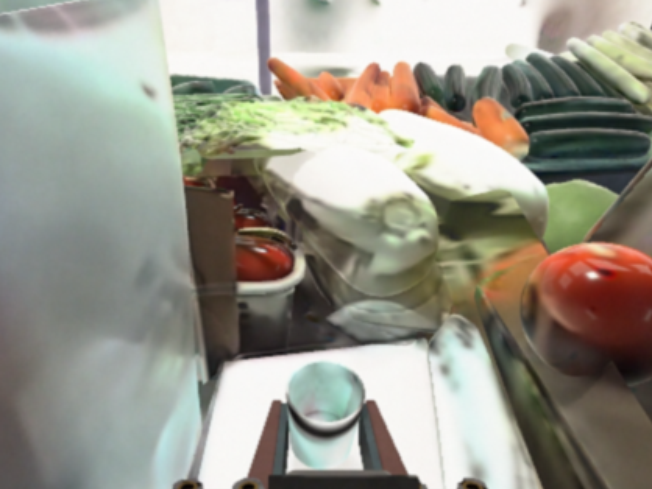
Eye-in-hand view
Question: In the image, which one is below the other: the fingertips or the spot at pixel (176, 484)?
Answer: The spot at pixel (176, 484)

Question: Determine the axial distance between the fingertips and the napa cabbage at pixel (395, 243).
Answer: 80 millimetres

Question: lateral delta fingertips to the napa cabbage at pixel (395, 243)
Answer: Right by 44 millimetres

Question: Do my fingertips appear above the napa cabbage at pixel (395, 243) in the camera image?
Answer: No

